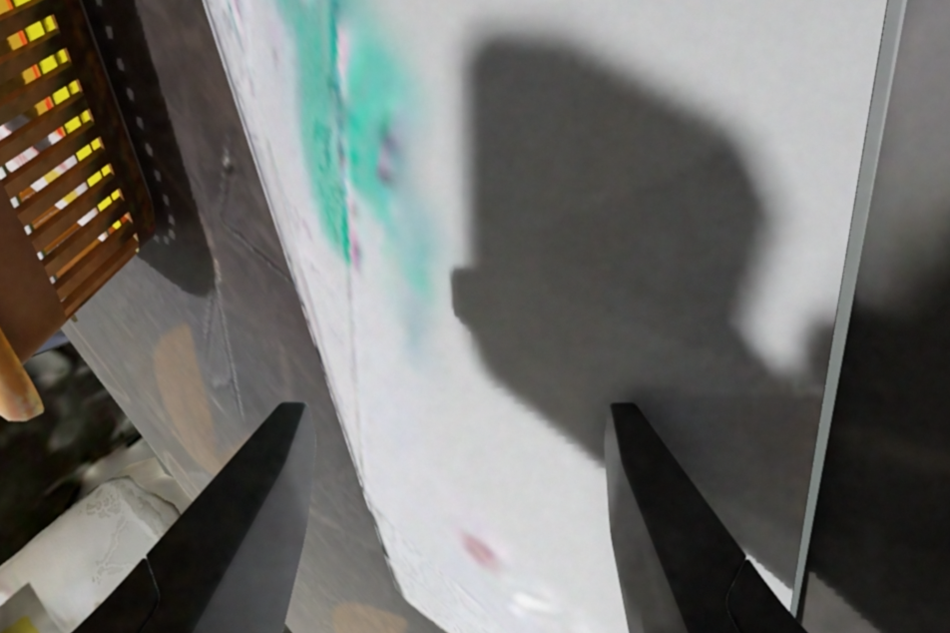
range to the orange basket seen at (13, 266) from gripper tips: 13.3 centimetres
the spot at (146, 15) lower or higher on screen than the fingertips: Higher
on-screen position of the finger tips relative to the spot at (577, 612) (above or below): Above
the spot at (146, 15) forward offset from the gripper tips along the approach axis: 9.0 centimetres
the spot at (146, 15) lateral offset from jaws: 7.1 centimetres to the left
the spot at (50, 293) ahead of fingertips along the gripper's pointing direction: 7.3 centimetres
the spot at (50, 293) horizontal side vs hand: Left
